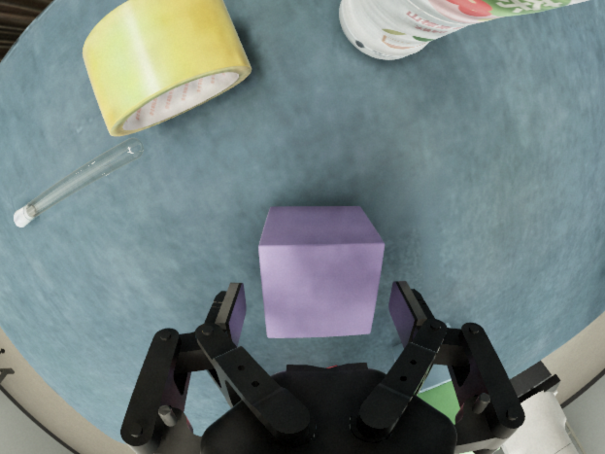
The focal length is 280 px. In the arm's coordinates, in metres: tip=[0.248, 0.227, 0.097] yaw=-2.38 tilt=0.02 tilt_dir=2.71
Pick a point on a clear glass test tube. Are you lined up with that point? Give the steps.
Clear glass test tube: pixel (58, 192)
Where the gripper would land: (313, 240)
Error right in the image ≈ -0.230 m
Error up in the image ≈ 0.049 m
Image right, in the arm's axes = (cos(yaw), sin(yaw)) = (cos(-2.38), sin(-2.38)) = (-0.724, -0.690)
Image up, in the arm's axes = (-sin(yaw), cos(yaw)) = (0.690, -0.724)
Move = error right * image right + error up * image up = -0.230 * (-0.724, -0.690) + 0.049 * (0.690, -0.724) = (0.200, 0.123) m
New position = tip + move = (0.248, 0.227) + (0.200, 0.123) = (0.448, 0.350) m
Distance to move = sqrt(0.200^2 + 0.123^2) = 0.235 m
Lined up (within 0.02 m)? 0.235 >= 0.02, so no
